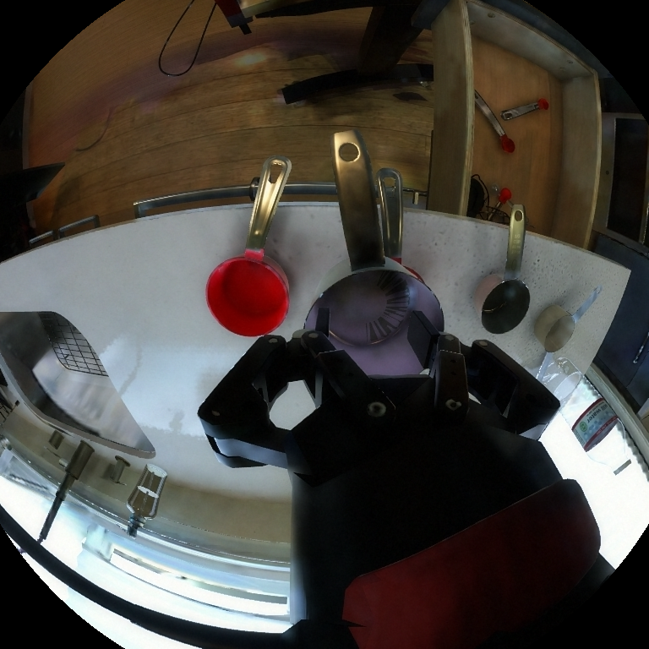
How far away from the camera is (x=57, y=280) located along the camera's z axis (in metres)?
0.228

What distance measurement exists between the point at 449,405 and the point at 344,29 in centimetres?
134.5

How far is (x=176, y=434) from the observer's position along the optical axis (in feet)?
1.255

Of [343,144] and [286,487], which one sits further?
[286,487]

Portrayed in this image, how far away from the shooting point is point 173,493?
0.507 metres

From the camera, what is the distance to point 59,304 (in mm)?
247

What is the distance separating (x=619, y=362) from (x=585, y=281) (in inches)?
54.85

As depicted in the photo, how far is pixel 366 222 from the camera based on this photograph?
4.65 inches

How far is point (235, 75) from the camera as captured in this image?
27.54 inches

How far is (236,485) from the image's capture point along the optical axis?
48.0cm

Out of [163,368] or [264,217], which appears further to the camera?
[163,368]

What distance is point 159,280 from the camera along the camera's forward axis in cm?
23.4

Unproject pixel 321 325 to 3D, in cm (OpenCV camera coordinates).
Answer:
(-0.2, 0.1, 13.9)

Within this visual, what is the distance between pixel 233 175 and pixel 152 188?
1.423ft

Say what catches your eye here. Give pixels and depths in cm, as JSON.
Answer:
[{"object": "red measuring spoon", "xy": [526, 110], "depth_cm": 21.8}, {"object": "small red measuring cup", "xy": [393, 250], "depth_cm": 18.8}, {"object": "beige measuring cup", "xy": [557, 332], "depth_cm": 25.3}, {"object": "clear plastic water bottle", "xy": [565, 380], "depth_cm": 25.1}, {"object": "large red measuring cup", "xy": [239, 293], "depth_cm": 24.0}, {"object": "medium measuring cup", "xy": [509, 308], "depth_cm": 23.3}]

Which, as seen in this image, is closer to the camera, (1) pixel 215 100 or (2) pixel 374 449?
(2) pixel 374 449

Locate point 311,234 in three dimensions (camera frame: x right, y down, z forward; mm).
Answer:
(-11, -76, 213)

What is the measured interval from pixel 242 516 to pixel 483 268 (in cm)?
67.6
